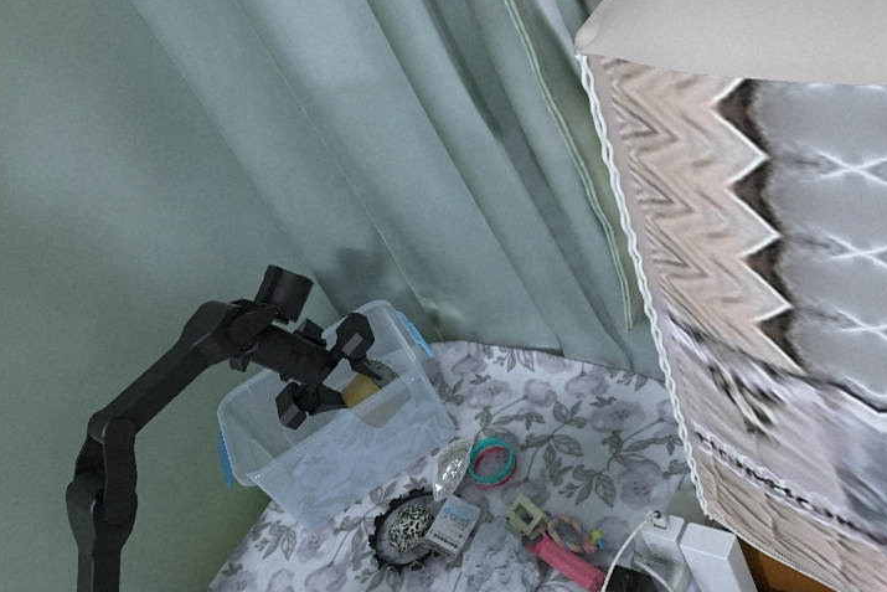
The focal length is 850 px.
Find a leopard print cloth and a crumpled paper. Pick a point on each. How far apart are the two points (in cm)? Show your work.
Leopard print cloth: pixel (408, 529), depth: about 112.1 cm
Crumpled paper: pixel (499, 559), depth: about 102.0 cm
Offset in the image plane: about 11.5 cm
Depth offset = 112.1 - 102.0 = 10.1 cm
Straight-line distance = sqrt(offset in the image plane^2 + depth offset^2) = sqrt(11.5^2 + 10.1^2) = 15.3 cm
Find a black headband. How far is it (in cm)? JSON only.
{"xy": [378, 523], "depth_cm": 120.0}
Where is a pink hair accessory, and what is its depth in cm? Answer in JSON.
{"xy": [551, 551], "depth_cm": 104.0}
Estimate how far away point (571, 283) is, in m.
1.098
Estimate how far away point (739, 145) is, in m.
0.559
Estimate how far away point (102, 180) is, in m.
1.179
